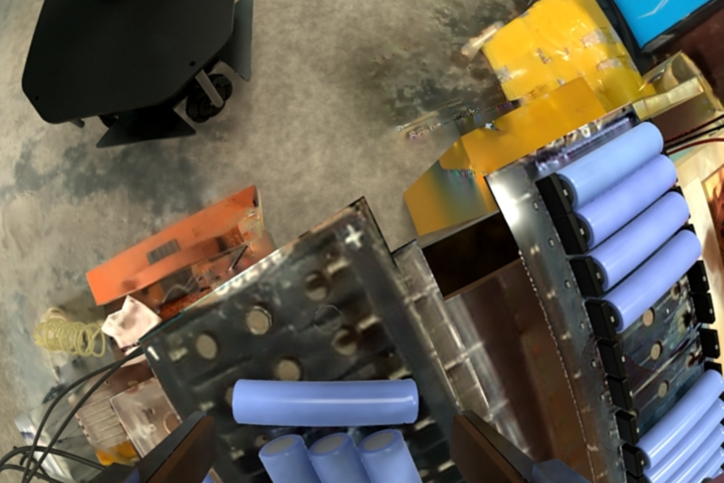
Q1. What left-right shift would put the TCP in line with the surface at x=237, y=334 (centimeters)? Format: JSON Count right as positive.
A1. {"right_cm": -3.7}

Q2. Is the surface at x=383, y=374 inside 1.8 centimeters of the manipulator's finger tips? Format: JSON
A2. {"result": false}

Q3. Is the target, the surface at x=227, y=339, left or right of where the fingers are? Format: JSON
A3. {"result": "left"}

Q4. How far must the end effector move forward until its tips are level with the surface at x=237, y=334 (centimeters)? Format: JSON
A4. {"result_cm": 3.7}

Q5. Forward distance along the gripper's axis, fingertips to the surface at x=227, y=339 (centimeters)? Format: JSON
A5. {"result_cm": 3.8}

